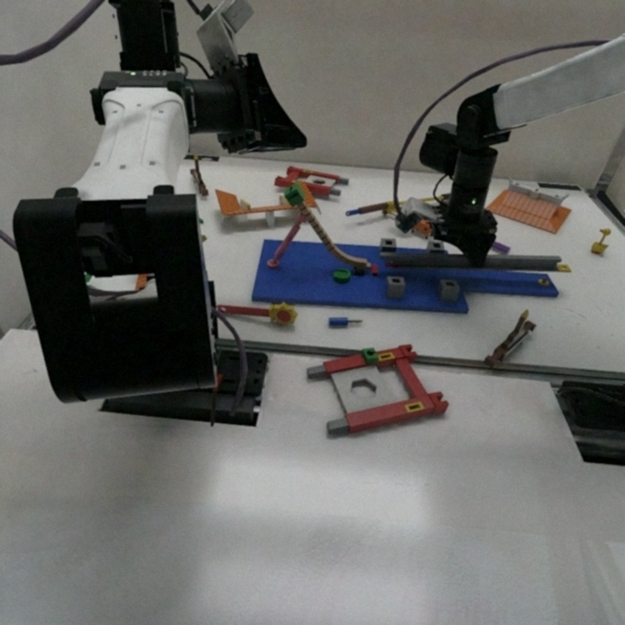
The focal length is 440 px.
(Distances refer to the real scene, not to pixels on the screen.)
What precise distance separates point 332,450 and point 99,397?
32.8cm

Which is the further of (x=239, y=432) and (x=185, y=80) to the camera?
(x=239, y=432)

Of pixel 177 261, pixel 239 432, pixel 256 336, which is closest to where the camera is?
pixel 177 261

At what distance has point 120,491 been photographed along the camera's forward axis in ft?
1.575

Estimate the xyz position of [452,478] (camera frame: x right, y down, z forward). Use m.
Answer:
(0.165, 0.195, 0.513)

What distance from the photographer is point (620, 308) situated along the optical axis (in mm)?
787

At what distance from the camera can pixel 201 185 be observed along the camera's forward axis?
102.6cm

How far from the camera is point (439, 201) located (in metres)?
0.737

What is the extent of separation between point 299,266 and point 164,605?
0.554 meters

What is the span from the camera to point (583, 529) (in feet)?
1.563

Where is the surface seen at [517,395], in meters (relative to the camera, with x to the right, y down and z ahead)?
(0.287, 0.116, 0.615)

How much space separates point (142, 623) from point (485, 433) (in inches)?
16.92

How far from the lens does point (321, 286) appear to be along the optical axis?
76.9 cm

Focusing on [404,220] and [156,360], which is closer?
[156,360]

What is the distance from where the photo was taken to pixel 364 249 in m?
0.869

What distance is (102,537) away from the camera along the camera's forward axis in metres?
0.444

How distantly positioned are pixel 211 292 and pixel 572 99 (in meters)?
0.483
